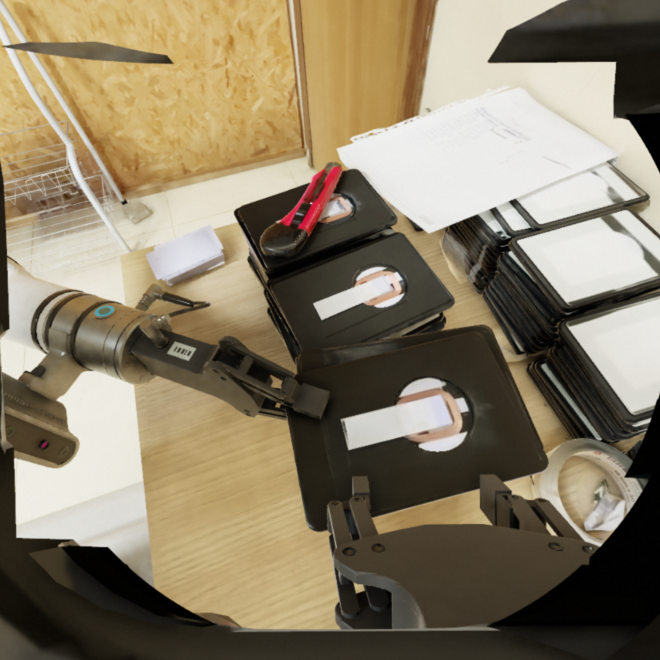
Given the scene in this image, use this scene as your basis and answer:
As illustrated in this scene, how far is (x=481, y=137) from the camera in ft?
1.653

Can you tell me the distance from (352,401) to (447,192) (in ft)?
1.007

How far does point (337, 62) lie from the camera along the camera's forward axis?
3.845 feet

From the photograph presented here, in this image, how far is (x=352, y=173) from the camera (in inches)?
17.58

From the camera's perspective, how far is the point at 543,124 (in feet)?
1.668

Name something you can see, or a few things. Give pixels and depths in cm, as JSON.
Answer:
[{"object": "white paper sheets", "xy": [534, 143], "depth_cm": 48.8}, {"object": "white strip", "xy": [413, 416], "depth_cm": 24.1}, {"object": "black case", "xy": [482, 441], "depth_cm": 23.1}, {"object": "white scrap", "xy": [610, 509], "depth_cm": 34.9}, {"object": "utility knife", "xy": [282, 238], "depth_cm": 37.3}, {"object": "white faced case", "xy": [590, 269], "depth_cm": 37.7}]

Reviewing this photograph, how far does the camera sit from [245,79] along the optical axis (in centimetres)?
156.9

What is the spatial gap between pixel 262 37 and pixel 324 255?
1533mm

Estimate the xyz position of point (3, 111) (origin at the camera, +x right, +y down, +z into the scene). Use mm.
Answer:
(-1187, -790, 1380)

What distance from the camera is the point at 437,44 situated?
721mm

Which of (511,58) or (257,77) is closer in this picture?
(511,58)

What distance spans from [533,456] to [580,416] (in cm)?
20.4

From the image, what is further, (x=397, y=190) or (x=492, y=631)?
(x=397, y=190)

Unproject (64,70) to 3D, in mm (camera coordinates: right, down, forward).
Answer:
(-941, -916, 1349)

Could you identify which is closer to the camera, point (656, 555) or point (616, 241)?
point (656, 555)

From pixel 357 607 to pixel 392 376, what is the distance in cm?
15.2

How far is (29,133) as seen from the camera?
1458 millimetres

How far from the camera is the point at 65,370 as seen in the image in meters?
0.277
